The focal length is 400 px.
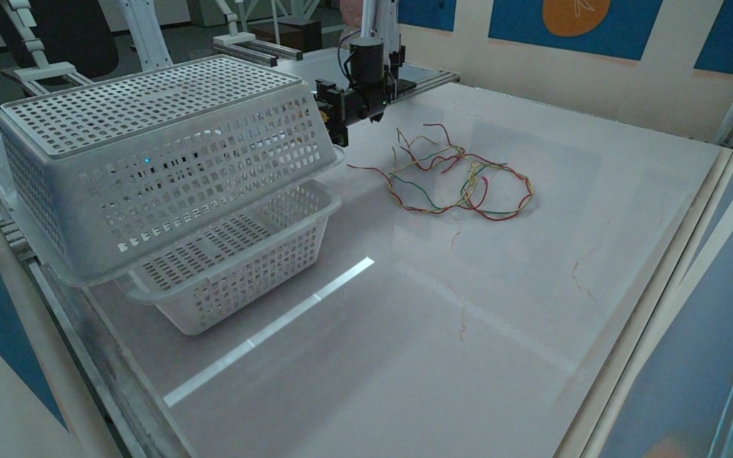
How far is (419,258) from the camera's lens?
1.899ft

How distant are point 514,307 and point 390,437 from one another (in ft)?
0.754

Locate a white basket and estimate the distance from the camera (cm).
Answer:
(71,233), 34.5 cm

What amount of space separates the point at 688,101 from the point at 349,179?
0.840 m

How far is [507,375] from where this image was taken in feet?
1.394

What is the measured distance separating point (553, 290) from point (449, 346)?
17.5cm

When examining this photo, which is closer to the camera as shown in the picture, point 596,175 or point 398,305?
point 398,305

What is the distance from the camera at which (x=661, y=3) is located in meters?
0.901

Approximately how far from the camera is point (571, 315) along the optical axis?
1.612ft

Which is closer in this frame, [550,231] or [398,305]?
[398,305]

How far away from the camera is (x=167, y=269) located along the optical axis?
0.554m

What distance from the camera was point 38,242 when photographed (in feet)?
1.325

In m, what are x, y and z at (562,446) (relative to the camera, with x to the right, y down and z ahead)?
(0.181, 0.201, 0.370)

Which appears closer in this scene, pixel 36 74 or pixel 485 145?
pixel 485 145

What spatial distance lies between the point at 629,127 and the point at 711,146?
0.163 meters

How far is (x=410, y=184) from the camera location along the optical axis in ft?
2.460

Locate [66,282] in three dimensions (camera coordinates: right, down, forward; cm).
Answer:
(-26.3, 4.7, 35.0)

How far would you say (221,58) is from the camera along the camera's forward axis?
1.883 feet
